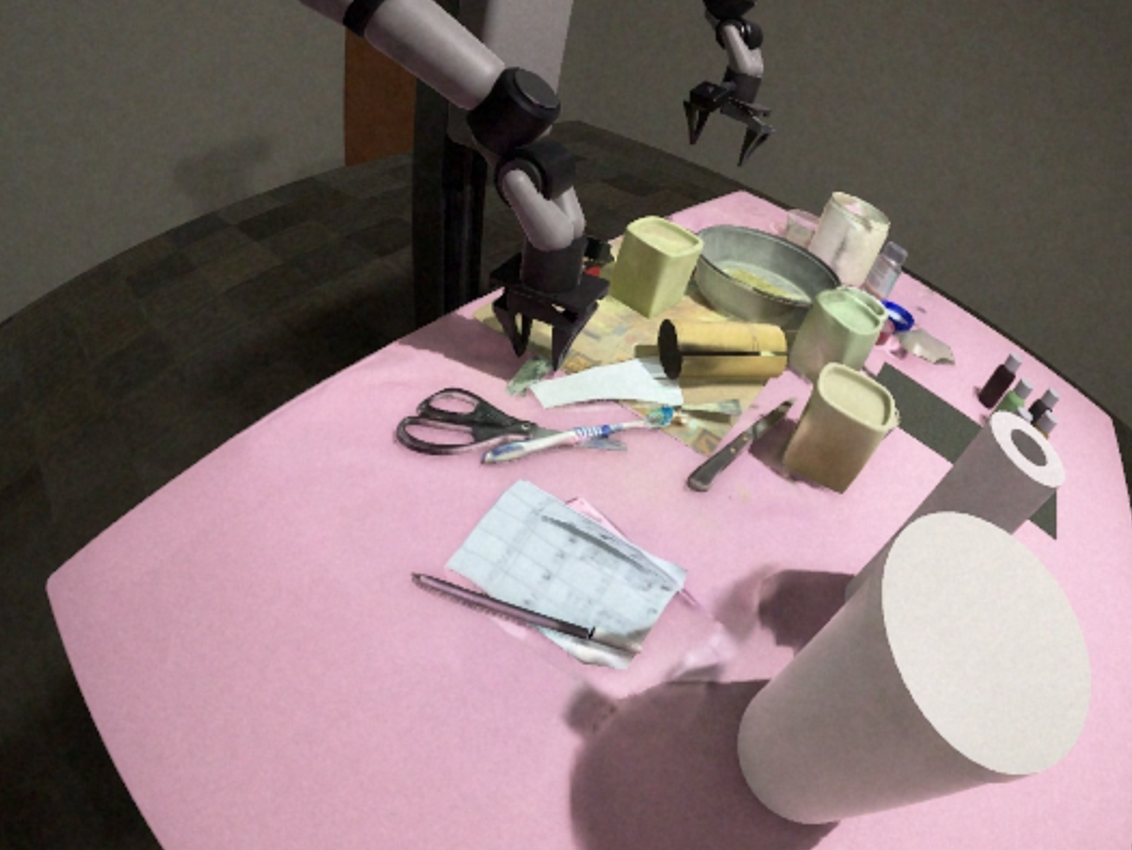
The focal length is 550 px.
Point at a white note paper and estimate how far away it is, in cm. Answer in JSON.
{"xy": [624, 600], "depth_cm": 40.9}
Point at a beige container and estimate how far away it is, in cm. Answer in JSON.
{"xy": [859, 402], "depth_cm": 51.0}
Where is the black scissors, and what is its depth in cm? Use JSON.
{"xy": [497, 430], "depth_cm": 49.1}
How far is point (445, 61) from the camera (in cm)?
33.9
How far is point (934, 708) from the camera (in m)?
0.177
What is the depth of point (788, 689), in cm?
29.0
